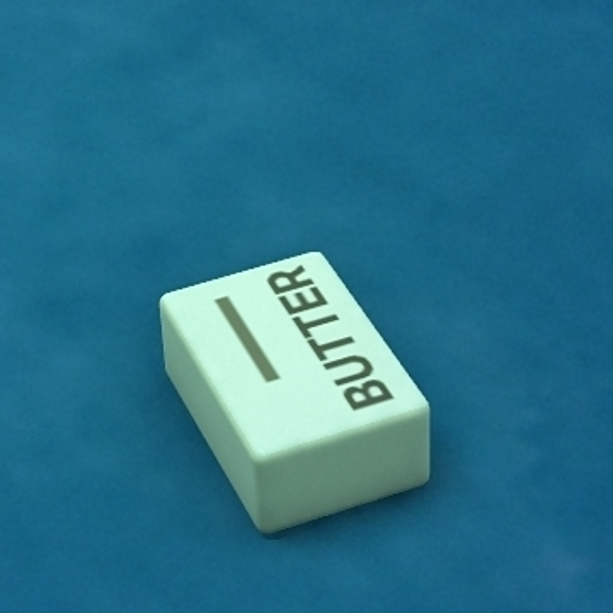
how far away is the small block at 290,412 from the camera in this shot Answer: 12.3 in
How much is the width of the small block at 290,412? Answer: 1.1 in
